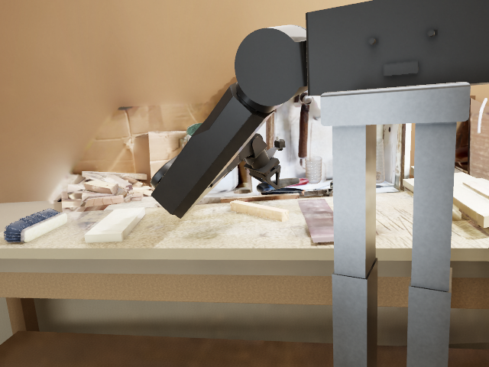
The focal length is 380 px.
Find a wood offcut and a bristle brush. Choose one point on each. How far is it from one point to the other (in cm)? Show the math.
Wood offcut: at (92, 183), depth: about 134.5 cm
Bristle brush: at (15, 231), depth: about 93.6 cm
Offset in the image plane: about 11.9 cm
Depth offset = 134.5 - 93.6 = 40.9 cm
Total distance = sqrt(offset in the image plane^2 + depth offset^2) = sqrt(11.9^2 + 40.9^2) = 42.6 cm
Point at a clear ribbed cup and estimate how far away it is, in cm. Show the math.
Position in the image: (314, 174)
Opposite edges: (313, 155), (313, 184)
Apparent size = 184 - 155 = 29 px
Actual size: about 11.4 cm
Distance from the camera = focal length * actual size / apparent size = 380 * 11.4 / 29 = 149.4 cm
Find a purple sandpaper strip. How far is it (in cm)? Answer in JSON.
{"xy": [319, 230], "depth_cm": 89.9}
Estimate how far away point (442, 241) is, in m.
0.432
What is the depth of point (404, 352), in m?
1.292
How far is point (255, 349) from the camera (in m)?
1.354
